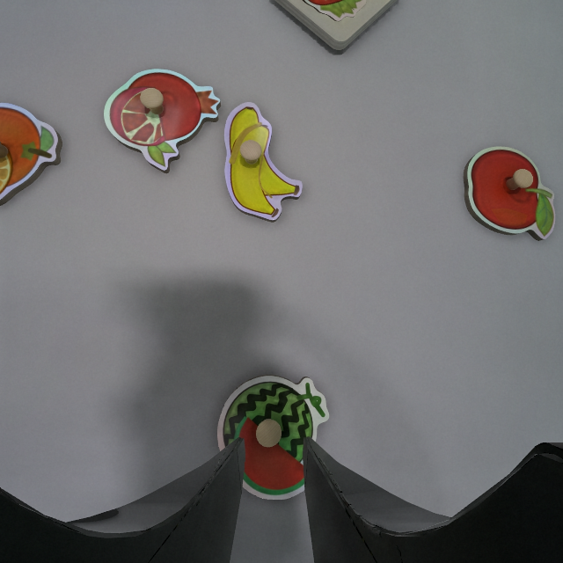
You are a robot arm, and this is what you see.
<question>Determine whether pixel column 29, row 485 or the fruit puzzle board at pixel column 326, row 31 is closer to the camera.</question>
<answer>pixel column 29, row 485</answer>
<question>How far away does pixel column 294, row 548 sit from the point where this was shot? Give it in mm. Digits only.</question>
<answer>134</answer>
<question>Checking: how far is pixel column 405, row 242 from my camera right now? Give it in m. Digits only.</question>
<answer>0.165</answer>
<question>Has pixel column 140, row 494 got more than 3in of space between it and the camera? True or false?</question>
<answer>true</answer>
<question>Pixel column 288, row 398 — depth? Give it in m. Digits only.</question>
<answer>0.141</answer>
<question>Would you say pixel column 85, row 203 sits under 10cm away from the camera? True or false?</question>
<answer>false</answer>
